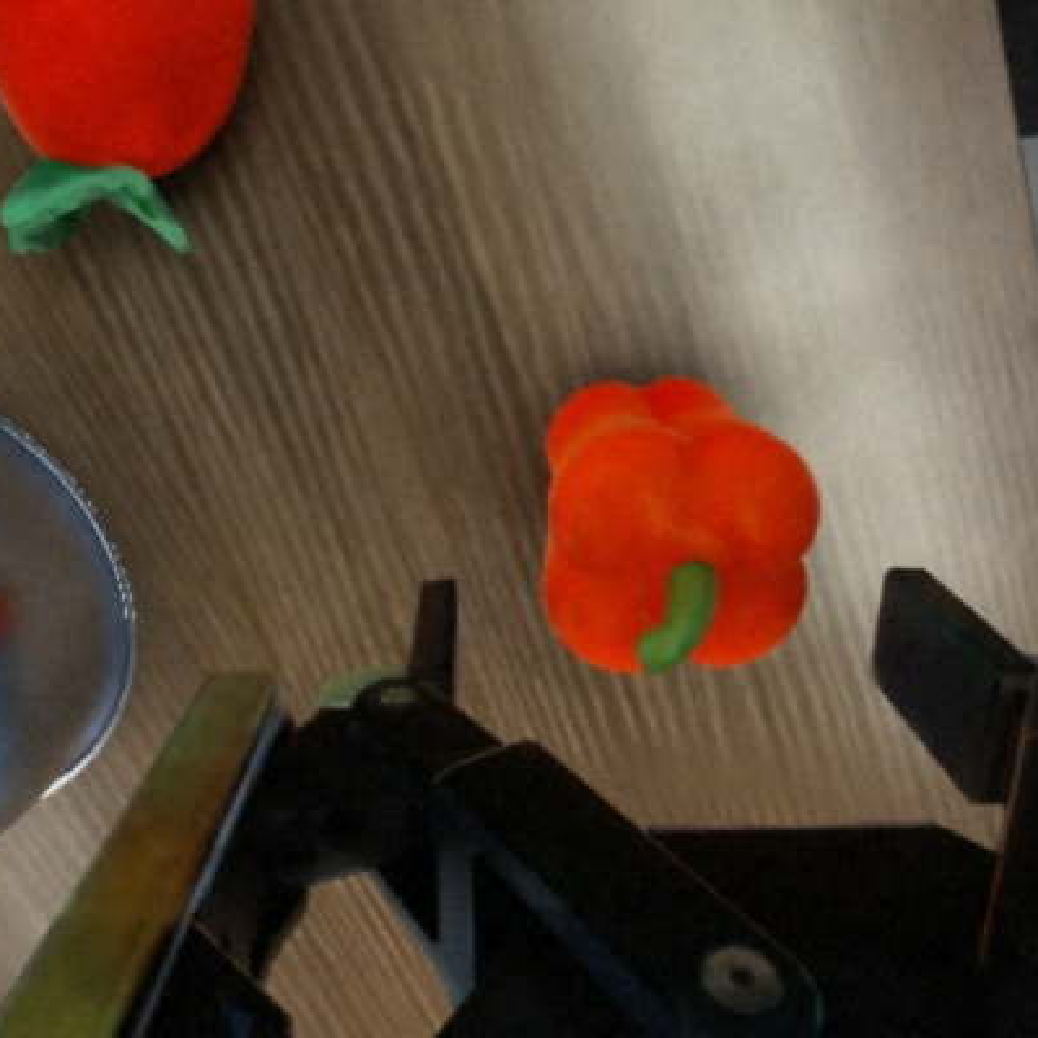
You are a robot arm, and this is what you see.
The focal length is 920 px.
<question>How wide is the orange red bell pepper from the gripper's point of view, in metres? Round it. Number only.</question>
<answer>0.04</answer>
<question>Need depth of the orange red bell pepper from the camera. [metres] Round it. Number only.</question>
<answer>0.14</answer>
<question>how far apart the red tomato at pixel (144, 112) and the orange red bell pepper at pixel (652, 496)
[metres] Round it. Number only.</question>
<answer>0.10</answer>
